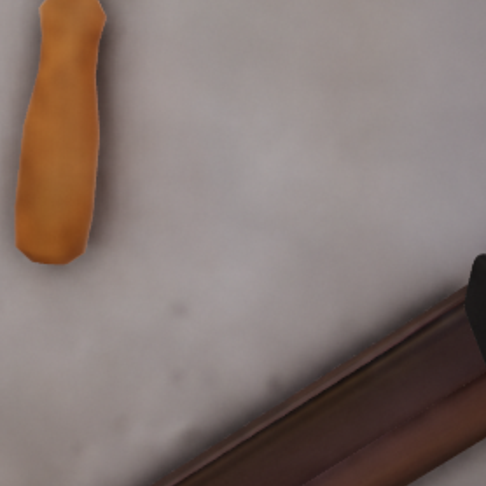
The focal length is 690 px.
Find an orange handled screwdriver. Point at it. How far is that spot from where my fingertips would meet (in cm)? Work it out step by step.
Where the fingertips would meet: pixel (199, 281), depth: about 11.1 cm
Orange handled screwdriver: pixel (70, 98), depth: about 25.0 cm
Ahead = object depth - fingertip depth = 25.0 - 11.1 = 13.9 cm
Right of the fingertips: about -4.1 cm
Down from the fingertips: about -5.4 cm
Straight-line distance = sqrt(ahead^2 + right^2 + down^2) = sqrt(13.9^2 + (-4.1)^2 + (-5.4)^2) = 15.5 cm
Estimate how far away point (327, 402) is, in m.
0.266
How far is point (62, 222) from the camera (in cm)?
25.1
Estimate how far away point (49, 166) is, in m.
0.249
